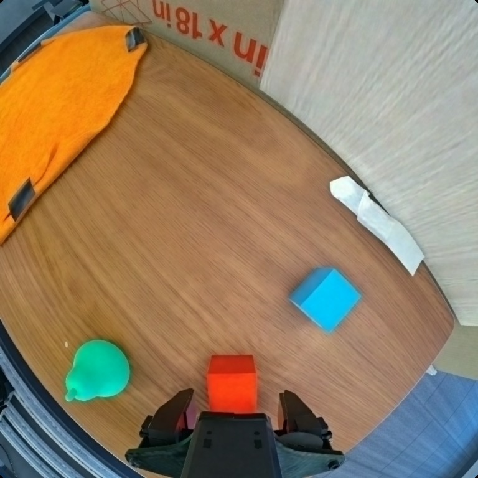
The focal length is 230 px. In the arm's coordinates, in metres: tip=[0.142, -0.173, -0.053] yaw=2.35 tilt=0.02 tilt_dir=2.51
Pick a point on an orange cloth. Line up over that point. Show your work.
Orange cloth: pixel (59, 94)
Going straight down, the gripper lands at: (235, 388)
Error right in the picture ≈ -0.190 m
Error up in the picture ≈ 0.267 m
Picture right, in the arm's axes = (cos(yaw), sin(yaw)) = (cos(2.35), sin(2.35)) = (-0.703, 0.711)
Picture up, in the arm's axes = (-sin(yaw), cos(yaw)) = (-0.711, -0.703)
Move = error right · picture right + error up · picture up = -0.190 · (-0.703, 0.711) + 0.267 · (-0.711, -0.703) = (-0.056, -0.323) m
New position = tip + move = (0.142, -0.173) + (-0.056, -0.323) = (0.086, -0.496) m
Distance to move = √((-0.056)² + (-0.323)²) = 0.328 m
Lined up already (within 0.02 m)? 0.328 ≥ 0.02, so no
